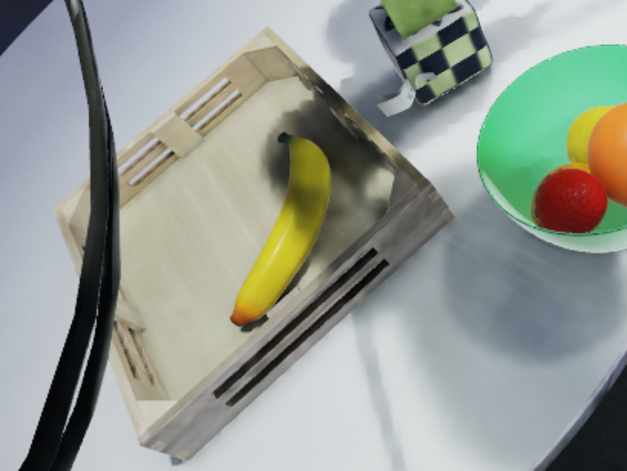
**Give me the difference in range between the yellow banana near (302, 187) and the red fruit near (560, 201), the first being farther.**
0.188m

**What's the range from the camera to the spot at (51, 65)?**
0.998m

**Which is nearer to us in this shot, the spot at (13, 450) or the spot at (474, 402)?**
The spot at (474, 402)

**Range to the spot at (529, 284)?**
0.488m

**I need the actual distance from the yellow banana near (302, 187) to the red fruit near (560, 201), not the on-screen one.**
0.246m

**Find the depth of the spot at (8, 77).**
1.040m

